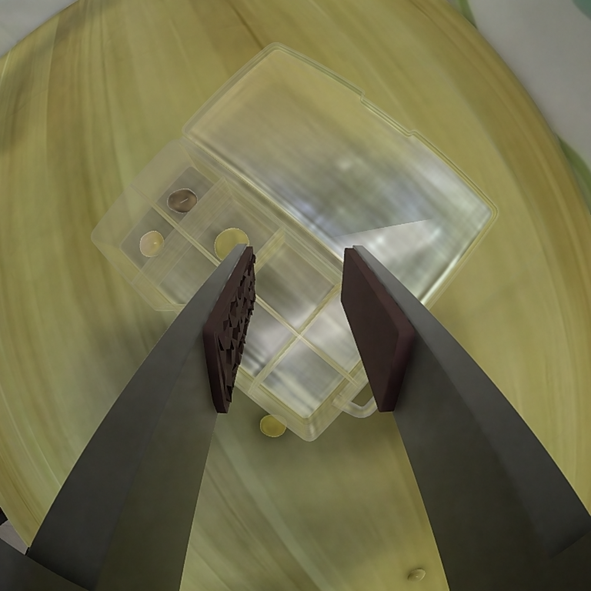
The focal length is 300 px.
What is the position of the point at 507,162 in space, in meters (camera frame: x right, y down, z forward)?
(0.146, -0.091, 0.153)

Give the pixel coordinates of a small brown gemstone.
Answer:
(189, 198)

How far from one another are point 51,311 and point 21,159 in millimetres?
131

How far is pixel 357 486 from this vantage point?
0.462 feet

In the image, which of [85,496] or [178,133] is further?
[178,133]

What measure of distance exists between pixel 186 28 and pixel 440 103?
197 millimetres

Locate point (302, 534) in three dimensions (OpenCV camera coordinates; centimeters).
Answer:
(0.4, 14.4, 13.8)

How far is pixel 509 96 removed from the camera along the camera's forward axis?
0.16m

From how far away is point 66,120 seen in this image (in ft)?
0.47

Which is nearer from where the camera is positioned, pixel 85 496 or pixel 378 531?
pixel 85 496

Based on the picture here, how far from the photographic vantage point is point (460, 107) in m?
0.15

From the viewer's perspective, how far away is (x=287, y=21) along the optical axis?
0.503 ft

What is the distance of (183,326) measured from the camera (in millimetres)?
45

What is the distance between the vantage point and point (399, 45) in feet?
0.51

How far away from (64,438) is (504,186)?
0.33 meters

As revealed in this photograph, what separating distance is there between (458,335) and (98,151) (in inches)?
9.63

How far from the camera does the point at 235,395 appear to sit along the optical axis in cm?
14.1

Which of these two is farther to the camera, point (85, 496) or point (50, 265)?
point (50, 265)
